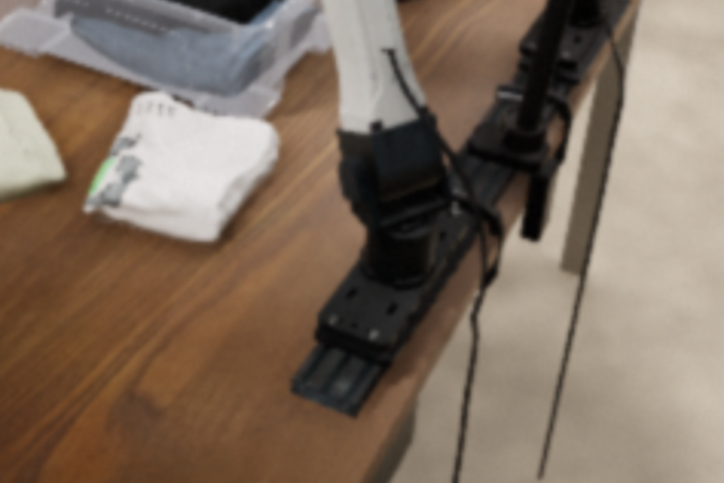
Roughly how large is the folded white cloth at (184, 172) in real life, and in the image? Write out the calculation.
Physical span ≈ 14.9 cm
Endpoints: (110, 150), (252, 192)
Span in pixels = √((252 − 110)² + (192 − 150)²) = 148 px
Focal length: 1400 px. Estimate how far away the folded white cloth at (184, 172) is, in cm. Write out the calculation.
Depth = focal length × physical span ÷ span in pixels = 1400 × 14.9 ÷ 148 = 140.9 cm
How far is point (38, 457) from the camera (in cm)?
113.5
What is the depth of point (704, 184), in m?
2.663
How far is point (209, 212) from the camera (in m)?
1.330
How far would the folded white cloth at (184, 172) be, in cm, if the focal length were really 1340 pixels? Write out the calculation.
Depth = focal length × physical span ÷ span in pixels = 1340 × 14.9 ÷ 148 = 134.9 cm
